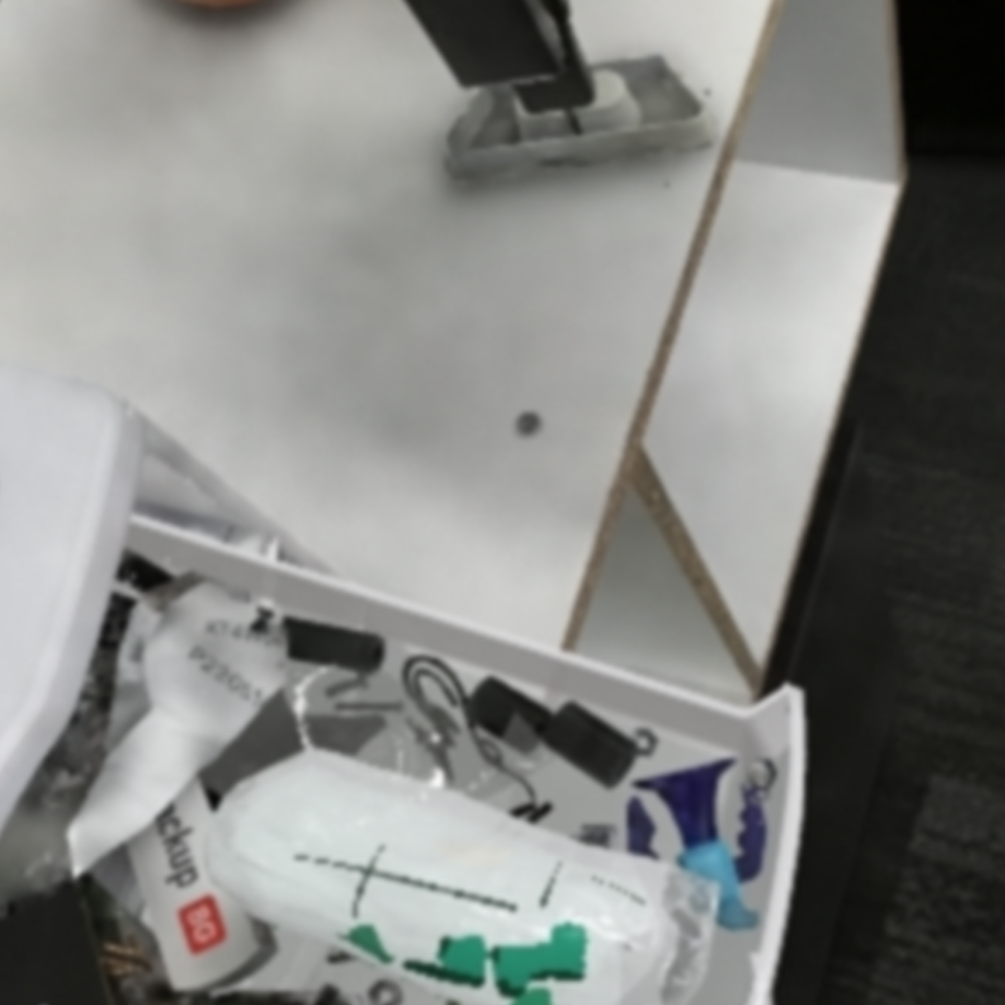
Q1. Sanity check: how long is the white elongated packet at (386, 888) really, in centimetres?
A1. 9.7

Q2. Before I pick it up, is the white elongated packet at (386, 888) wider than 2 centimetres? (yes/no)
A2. yes

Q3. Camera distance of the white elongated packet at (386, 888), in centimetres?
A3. 26.5

